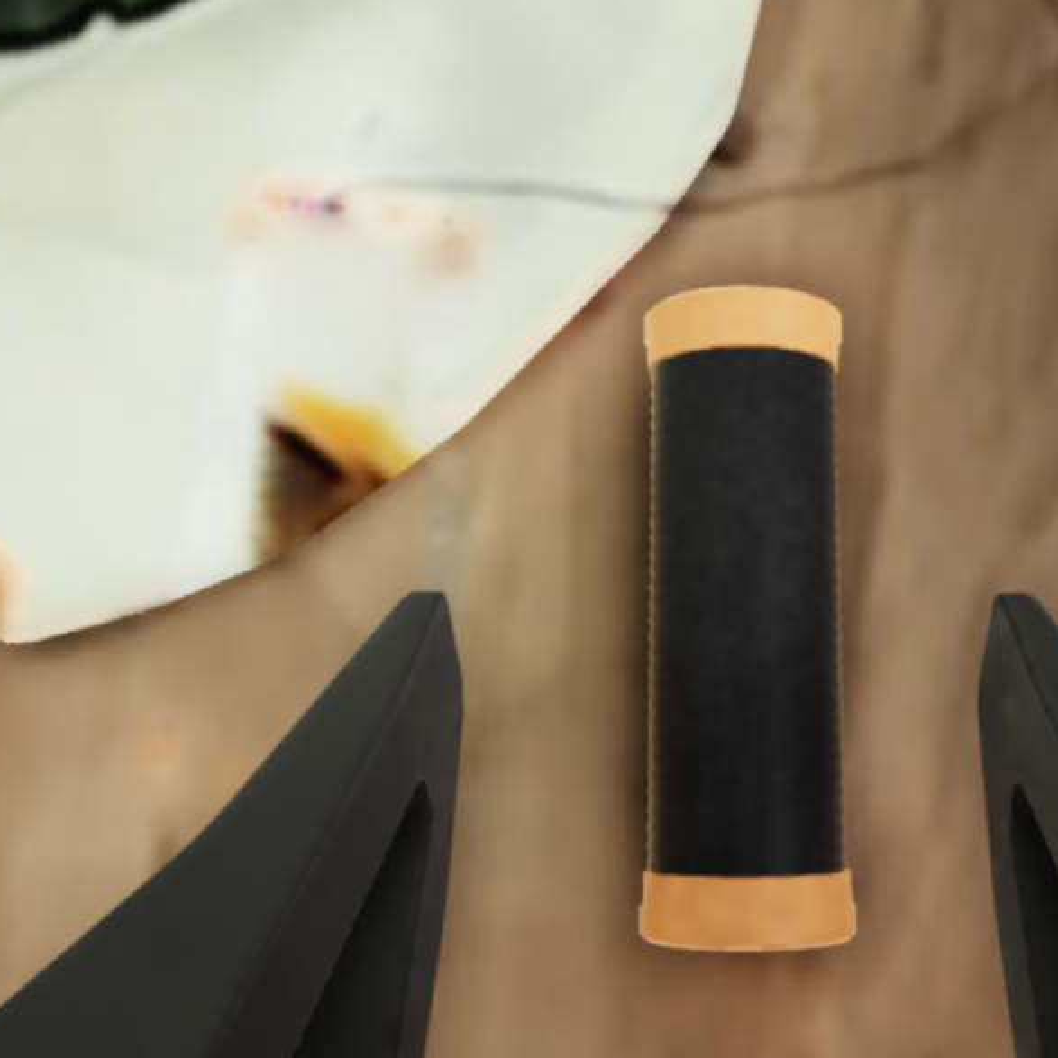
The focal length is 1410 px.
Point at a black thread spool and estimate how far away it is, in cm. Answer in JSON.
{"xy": [743, 739], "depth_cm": 11.9}
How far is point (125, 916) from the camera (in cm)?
7.6
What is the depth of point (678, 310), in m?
0.129
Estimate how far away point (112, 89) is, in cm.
13.1
